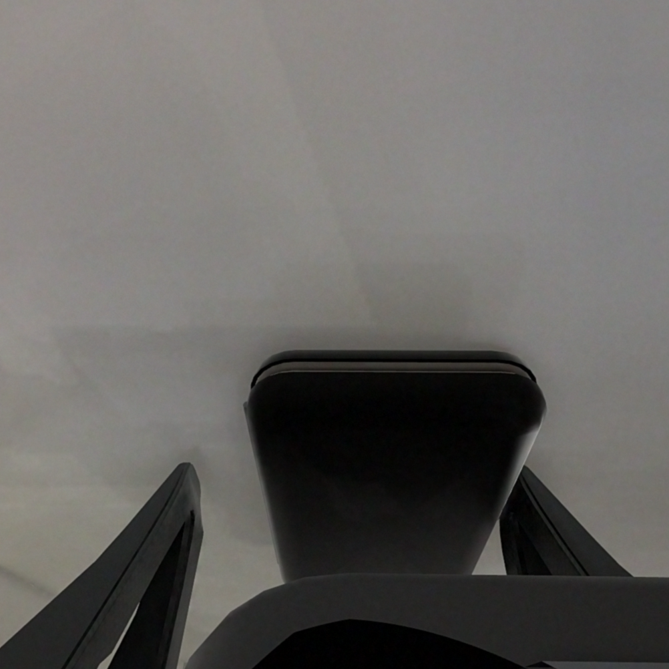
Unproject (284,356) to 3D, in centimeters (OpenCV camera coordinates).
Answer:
(-1.1, 0.5, 9.3)

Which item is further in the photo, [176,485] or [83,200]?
[176,485]

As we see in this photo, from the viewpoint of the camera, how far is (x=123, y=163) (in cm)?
7.5

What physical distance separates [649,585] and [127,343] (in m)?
0.10

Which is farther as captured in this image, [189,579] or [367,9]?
[189,579]

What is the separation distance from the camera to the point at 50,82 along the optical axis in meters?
0.07

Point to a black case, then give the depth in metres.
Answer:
(338,478), 0.100 metres

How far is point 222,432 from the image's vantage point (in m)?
0.12

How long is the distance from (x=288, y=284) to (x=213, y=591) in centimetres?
17.3

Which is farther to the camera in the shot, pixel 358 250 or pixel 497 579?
pixel 358 250

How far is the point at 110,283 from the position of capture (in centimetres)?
9.1

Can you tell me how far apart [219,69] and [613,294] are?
87mm

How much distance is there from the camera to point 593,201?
3.09 inches

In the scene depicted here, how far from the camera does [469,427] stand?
0.287 feet

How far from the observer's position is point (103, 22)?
63 mm

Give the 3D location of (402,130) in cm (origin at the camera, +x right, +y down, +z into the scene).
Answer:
(1.1, -3.4, 7.1)

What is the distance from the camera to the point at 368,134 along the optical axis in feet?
0.23

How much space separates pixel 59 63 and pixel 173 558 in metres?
0.11
